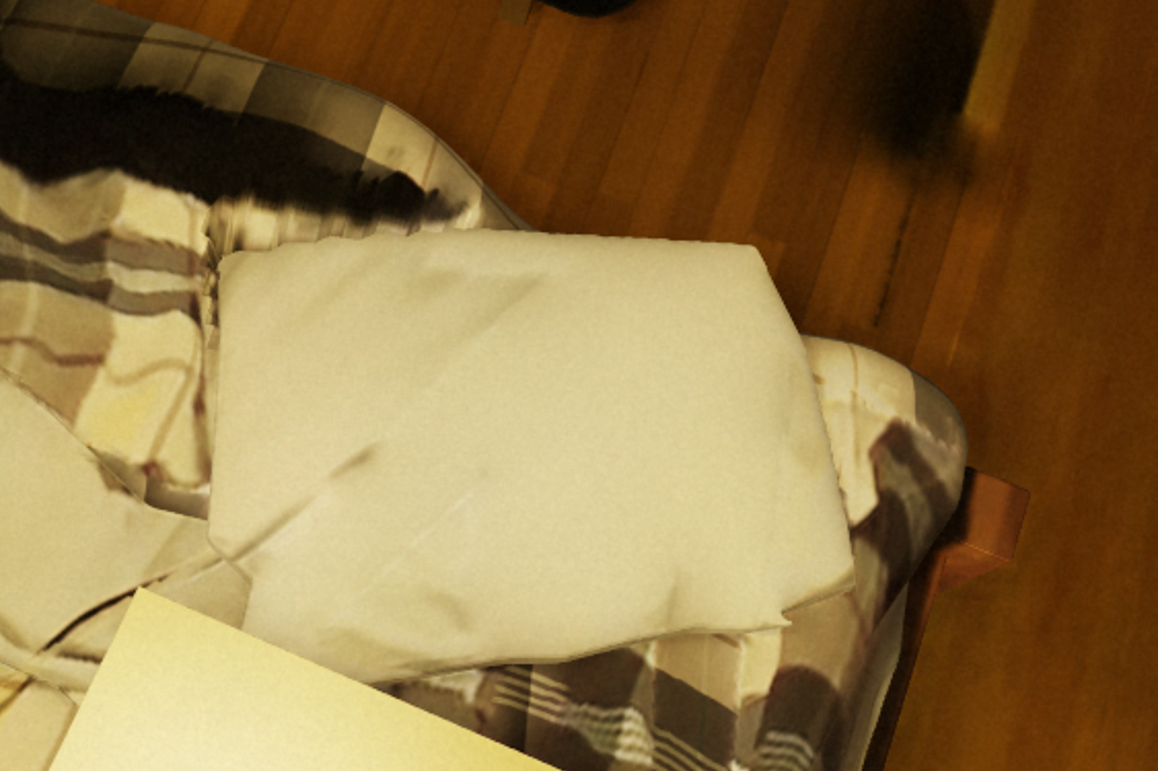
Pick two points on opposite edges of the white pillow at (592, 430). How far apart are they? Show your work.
True size: about 57.5 cm
Edge pixels: (210, 479), (820, 402)
Size in pixels = sqrt((820 - 210)^2 + (479 - 402)^2) = 615 px
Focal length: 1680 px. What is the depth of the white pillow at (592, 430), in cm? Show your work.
Depth = focal length * true size / size in pixels = 1680 * 57.5 / 615 = 157.1 cm
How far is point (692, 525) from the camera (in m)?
1.534
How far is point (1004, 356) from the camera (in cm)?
245.6
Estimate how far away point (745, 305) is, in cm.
160.5
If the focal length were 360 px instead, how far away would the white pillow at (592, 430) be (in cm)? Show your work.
Depth = focal length * true size / size in pixels = 360 * 57.5 / 615 = 33.7 cm
